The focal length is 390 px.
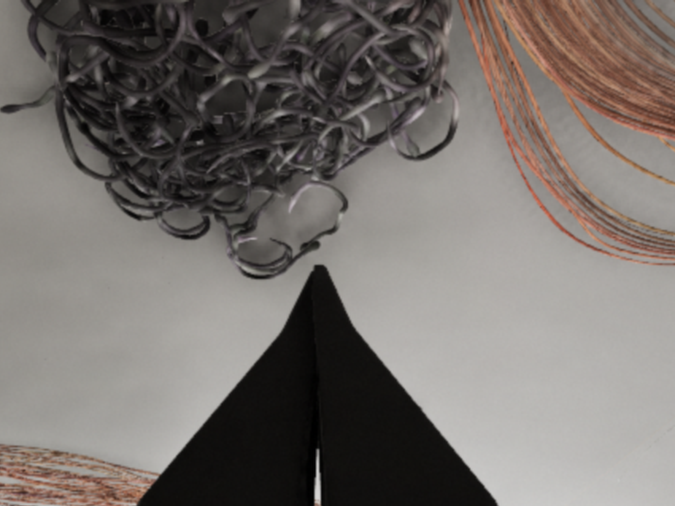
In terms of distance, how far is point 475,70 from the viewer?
0.323 ft

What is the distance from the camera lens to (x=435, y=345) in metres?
0.176

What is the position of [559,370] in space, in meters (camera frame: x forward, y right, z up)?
(0.191, 0.105, -0.056)

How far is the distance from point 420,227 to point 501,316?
0.061 metres

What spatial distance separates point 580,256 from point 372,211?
0.077 meters

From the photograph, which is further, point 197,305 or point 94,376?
point 94,376

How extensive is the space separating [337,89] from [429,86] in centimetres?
2.1

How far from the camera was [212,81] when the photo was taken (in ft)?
0.311

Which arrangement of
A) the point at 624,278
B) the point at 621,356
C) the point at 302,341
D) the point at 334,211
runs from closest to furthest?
the point at 302,341
the point at 334,211
the point at 624,278
the point at 621,356

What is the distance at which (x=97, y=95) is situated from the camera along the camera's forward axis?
0.100 meters

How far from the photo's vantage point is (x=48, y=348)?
6.84 inches

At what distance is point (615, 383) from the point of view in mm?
199

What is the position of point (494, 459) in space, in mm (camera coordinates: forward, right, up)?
(262, 103, -136)

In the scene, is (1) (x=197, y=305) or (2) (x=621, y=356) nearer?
(1) (x=197, y=305)

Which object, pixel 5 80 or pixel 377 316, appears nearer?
pixel 5 80

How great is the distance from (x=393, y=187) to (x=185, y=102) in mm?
62

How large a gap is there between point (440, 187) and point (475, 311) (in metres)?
0.064

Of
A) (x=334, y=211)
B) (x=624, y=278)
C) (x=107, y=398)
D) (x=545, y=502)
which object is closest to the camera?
(x=334, y=211)

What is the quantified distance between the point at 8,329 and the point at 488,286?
0.656ft

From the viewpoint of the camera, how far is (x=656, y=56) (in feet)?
0.297

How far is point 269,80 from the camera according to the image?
0.087 metres

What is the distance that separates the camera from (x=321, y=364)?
0.068 metres

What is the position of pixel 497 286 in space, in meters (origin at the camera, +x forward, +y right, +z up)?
(0.151, 0.060, -0.013)
